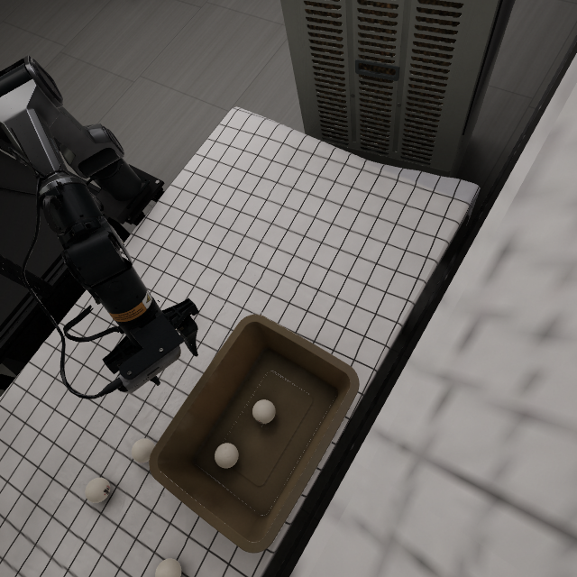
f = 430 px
Between the brown box @ (265, 352) and the spot at (32, 253), which is further from where the shot was taken? Answer in JSON. -> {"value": "spot at (32, 253)"}
Report the depth value at the white table tennis ball @ (98, 494). Answer in cm. Answer in JSON. -> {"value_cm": 72.4}
Estimate depth: the spot at (288, 556). Answer in cm. Answer in JSON. -> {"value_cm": 125.8}
Say whether the spot at (223, 102) sits closer to the lens than the spot at (165, 467) does. Answer in JSON. -> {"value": false}
does the camera sit more than 40 centimetres from the spot at (65, 133)
Answer in JSON. -> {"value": true}
please estimate depth for the spot at (315, 372)
Answer in cm. Answer in JSON. -> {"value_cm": 76.1}
